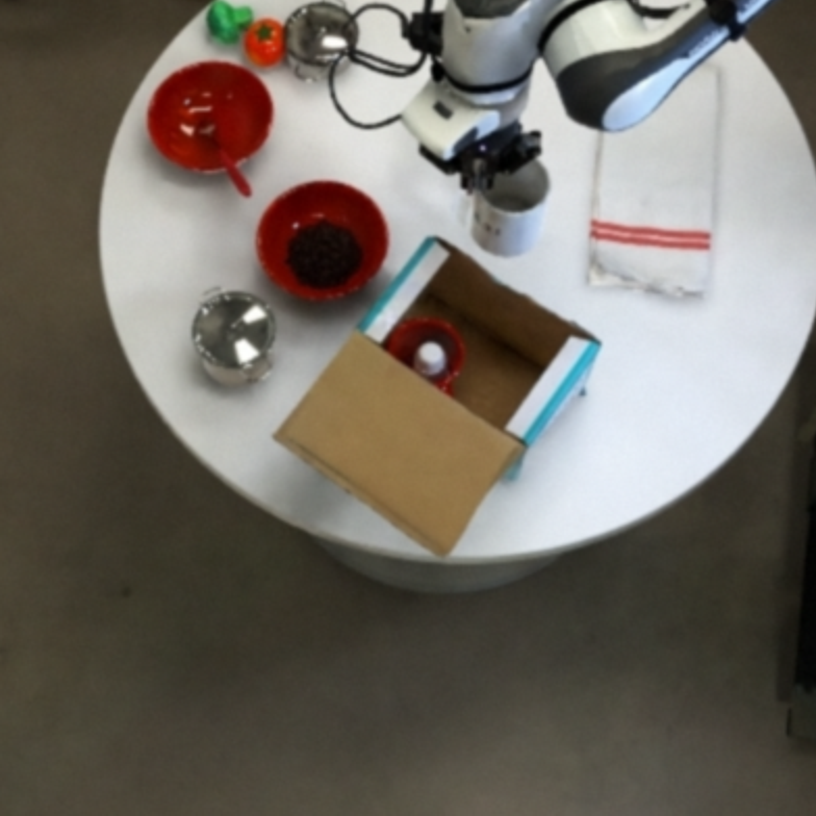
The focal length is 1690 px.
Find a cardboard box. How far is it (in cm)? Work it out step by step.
Location: (423, 492)
Opposite edges: (356, 326), (524, 457)
Span in pixels = sqrt((524 - 356)^2 + (457 - 326)^2) = 213 px
Physical span ≈ 23.8 cm
Distance from the camera = focal length * physical span / span in pixels = 1690 * 23.8 / 213 = 188.8 cm
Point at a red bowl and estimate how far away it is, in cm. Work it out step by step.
Location: (246, 119)
Opposite edges: (167, 158), (252, 73)
Span in pixels = sqrt((252 - 167)^2 + (158 - 73)^2) = 120 px
Physical span ≈ 16.1 cm
Distance from the camera = focal length * physical span / span in pixels = 1690 * 16.1 / 120 = 226.7 cm
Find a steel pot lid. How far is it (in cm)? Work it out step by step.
Location: (248, 321)
Opposite edges: (191, 329), (276, 329)
Span in pixels = 276 - 191 = 85 px
Physical span ≈ 10.1 cm
Distance from the camera = focal length * physical span / span in pixels = 1690 * 10.1 / 85 = 200.8 cm
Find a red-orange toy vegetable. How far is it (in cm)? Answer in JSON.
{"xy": [259, 40], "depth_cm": 220.1}
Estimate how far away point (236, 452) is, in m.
2.01
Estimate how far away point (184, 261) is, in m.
2.12
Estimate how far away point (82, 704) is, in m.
2.63
